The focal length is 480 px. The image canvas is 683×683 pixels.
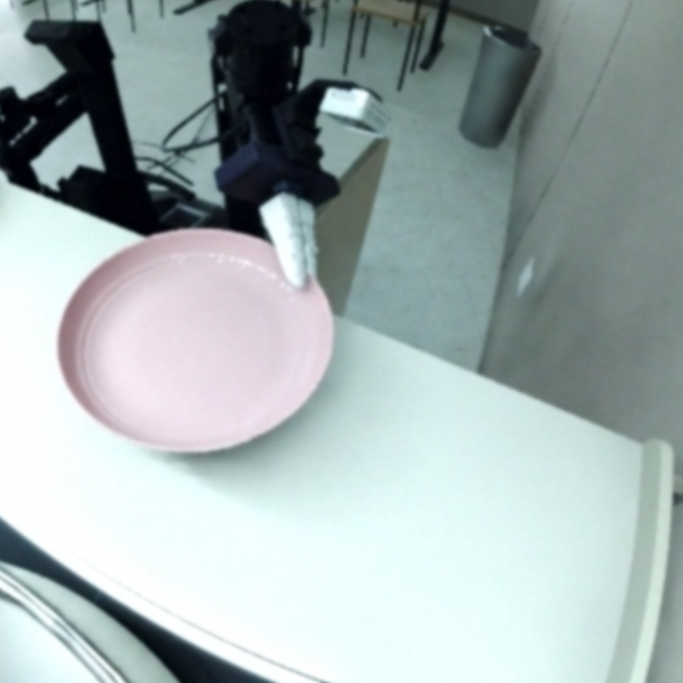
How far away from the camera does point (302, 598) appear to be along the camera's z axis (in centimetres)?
27.9

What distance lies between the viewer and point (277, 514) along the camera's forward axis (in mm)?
308

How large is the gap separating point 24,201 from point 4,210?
2.5 centimetres

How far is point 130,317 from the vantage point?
0.33 m

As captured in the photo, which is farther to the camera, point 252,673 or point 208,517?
point 208,517

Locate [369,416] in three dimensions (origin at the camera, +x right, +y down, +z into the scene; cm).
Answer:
(2.2, 5.7, 36.0)

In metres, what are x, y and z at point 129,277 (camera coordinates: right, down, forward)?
(-0.169, -0.050, 0.351)

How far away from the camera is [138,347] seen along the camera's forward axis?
0.32 m

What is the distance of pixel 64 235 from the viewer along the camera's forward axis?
41.0 cm

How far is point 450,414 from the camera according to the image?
0.37 m

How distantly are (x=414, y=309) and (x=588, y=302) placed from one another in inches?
33.51

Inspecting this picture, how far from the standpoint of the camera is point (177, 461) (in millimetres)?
315

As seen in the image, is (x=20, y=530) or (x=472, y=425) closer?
(x=20, y=530)

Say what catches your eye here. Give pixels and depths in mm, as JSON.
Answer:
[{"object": "pink dish", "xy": [190, 373], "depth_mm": 312}]

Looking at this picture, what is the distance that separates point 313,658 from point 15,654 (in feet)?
0.60

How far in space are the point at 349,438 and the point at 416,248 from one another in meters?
1.53

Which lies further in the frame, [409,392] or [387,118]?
[409,392]

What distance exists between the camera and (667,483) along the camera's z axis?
33.0cm
